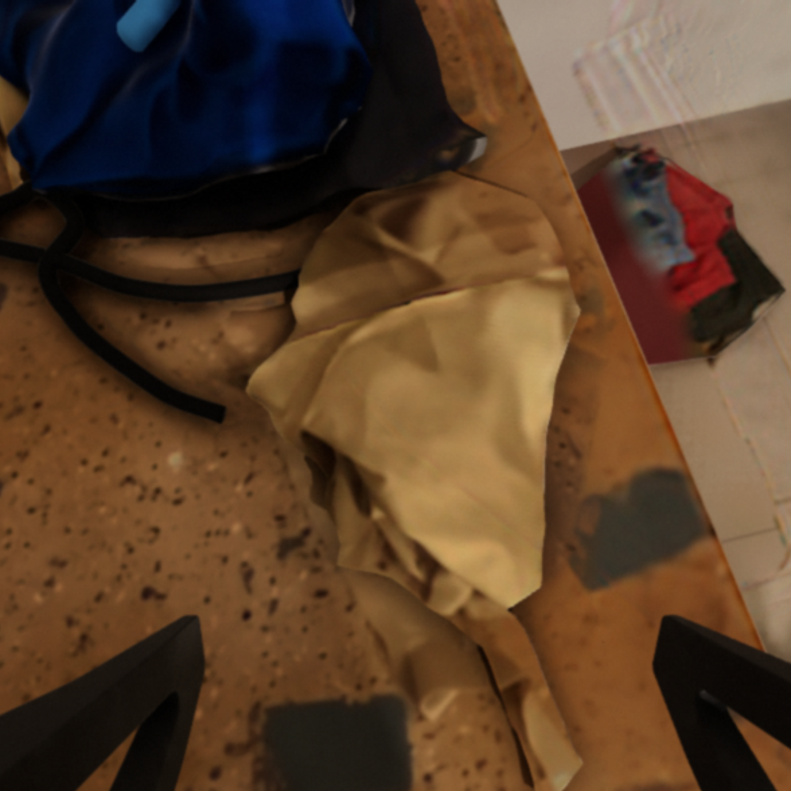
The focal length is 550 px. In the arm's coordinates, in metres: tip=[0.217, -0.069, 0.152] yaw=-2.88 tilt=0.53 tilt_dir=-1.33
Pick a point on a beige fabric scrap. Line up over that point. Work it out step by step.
Beige fabric scrap: pixel (412, 452)
Spot straight below the gripper: (405, 599)
Error right in the picture ≈ 0.001 m
Error up in the picture ≈ 0.047 m
Picture right, in the arm's axes = (cos(yaw), sin(yaw)) = (cos(-2.88), sin(-2.88)) = (-0.966, -0.259)
Picture up, in the arm's axes = (-sin(yaw), cos(yaw)) = (0.259, -0.966)
Move = error right · picture right + error up · picture up = 0.001 · (-0.966, -0.259) + 0.047 · (0.259, -0.966) = (0.011, -0.046) m
New position = tip + move = (0.217, -0.069) + (0.011, -0.046) = (0.228, -0.115) m
Length of the move = √(0.011² + (-0.046)²) = 0.047 m
Lined up before moving (within 0.02 m)? 0.047 ≥ 0.02, so no
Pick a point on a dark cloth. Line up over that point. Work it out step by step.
Dark cloth: pixel (402, 141)
Spot straight below the gripper: (405, 599)
Error right in the picture ≈ -0.001 m
Error up in the picture ≈ 0.166 m
Picture right, in the arm's axes = (cos(yaw), sin(yaw)) = (cos(-2.88), sin(-2.88)) = (-0.966, -0.259)
Picture up, in the arm's axes = (-sin(yaw), cos(yaw)) = (0.259, -0.966)
Move = error right · picture right + error up · picture up = -0.001 · (-0.966, -0.259) + 0.166 · (0.259, -0.966) = (0.044, -0.160) m
New position = tip + move = (0.217, -0.069) + (0.044, -0.160) = (0.261, -0.229) m
Length of the move = √(0.044² + (-0.160)²) = 0.166 m
Lined up before moving (within 0.02 m)? 0.166 ≥ 0.02, so no
